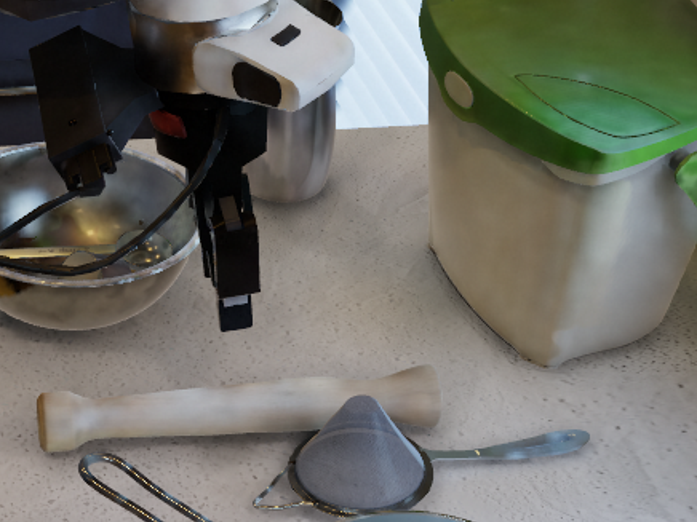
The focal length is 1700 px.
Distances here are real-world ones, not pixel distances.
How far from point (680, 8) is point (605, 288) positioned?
224mm

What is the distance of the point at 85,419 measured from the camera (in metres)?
1.129

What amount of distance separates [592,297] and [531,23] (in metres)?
0.206

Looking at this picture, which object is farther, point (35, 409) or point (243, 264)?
point (35, 409)

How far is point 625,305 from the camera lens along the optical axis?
127.0 centimetres

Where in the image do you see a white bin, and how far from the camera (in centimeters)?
(605, 203), 117.1 centimeters

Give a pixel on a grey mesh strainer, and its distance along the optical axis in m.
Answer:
(362,465), 1.105 m

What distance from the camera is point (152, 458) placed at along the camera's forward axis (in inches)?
45.25

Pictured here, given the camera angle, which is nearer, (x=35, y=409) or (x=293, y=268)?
(x=35, y=409)

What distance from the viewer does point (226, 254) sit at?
1.013 m

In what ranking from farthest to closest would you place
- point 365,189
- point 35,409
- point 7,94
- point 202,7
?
point 7,94, point 365,189, point 35,409, point 202,7

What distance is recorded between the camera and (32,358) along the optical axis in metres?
1.226

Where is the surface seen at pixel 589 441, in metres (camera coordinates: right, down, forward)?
(0.172, 0.129, 1.215)

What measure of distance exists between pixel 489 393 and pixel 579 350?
0.085 meters

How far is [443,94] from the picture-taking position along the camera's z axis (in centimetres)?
123.7

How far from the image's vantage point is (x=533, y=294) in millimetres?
1244

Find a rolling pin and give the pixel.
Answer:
[419,399]

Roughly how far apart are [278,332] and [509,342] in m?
0.176

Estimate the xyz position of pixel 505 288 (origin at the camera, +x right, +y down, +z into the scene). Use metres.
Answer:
(0.118, 0.020, 1.268)

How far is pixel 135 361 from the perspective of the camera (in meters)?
1.236
